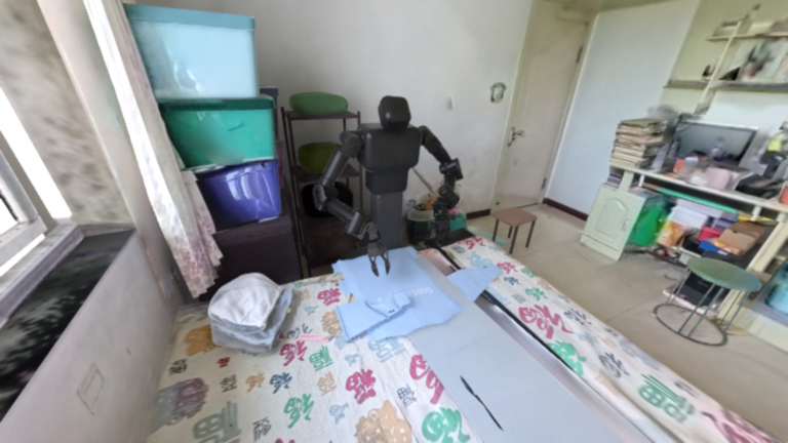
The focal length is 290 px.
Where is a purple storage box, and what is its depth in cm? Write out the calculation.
Pixel: (223, 188)
Opposite edges: (229, 165), (238, 227)
Apparent size = sqrt((238 - 229)**2 + (227 - 165)**2) = 63 px
True size ~ 30.1 cm
Distance = focal length * true size / apparent size = 290 * 30.1 / 63 = 138.6 cm
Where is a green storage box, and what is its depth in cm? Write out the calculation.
Pixel: (232, 128)
Opposite edges: (215, 98), (218, 166)
Apparent size = sqrt((218 - 215)**2 + (166 - 98)**2) = 68 px
True size ~ 27.6 cm
Distance = focal length * true size / apparent size = 290 * 27.6 / 68 = 117.7 cm
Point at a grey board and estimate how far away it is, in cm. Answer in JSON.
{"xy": [481, 346], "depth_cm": 119.9}
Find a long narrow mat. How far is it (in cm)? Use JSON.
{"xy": [537, 349], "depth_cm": 120.3}
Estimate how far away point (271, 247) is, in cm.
150.4
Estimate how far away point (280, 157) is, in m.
1.757
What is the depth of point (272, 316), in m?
1.248
